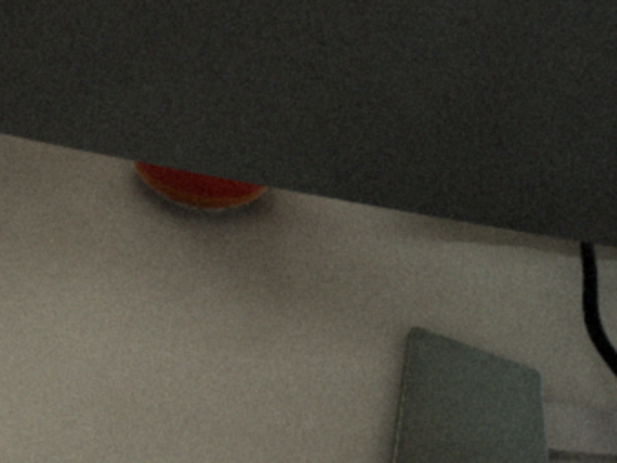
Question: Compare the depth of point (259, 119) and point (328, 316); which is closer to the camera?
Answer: Point (259, 119).

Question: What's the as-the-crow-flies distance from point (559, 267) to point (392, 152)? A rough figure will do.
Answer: 24 cm.

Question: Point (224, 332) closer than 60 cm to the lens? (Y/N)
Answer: Y.

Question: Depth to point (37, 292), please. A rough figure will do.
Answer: 23 cm.

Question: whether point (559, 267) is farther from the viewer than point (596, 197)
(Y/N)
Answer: Y.

